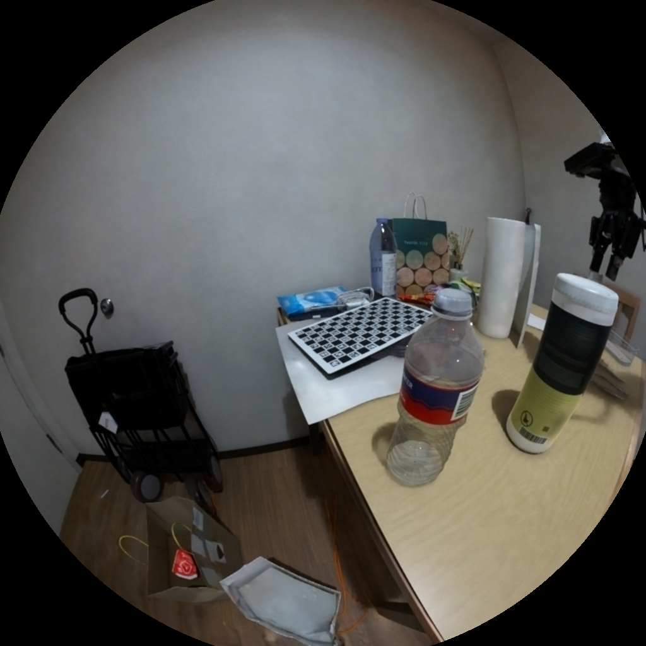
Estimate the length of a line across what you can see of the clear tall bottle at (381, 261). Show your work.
Actual size ≈ 7.7 cm
Endpoints: (369, 262), (396, 261)
Size in pixels = √((396 − 369)² + (262 − 261)²) = 27 px
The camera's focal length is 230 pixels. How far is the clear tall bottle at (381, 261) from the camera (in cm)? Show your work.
Distance from the camera = focal length × actual size / size in pixels = 230 × 7.7 / 27 = 65.6 cm
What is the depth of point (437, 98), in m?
0.614
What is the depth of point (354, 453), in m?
0.251
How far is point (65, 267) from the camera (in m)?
0.481
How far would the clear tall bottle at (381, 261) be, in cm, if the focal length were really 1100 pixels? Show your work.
Distance from the camera = focal length × actual size / size in pixels = 1100 × 7.7 / 27 = 313.7 cm
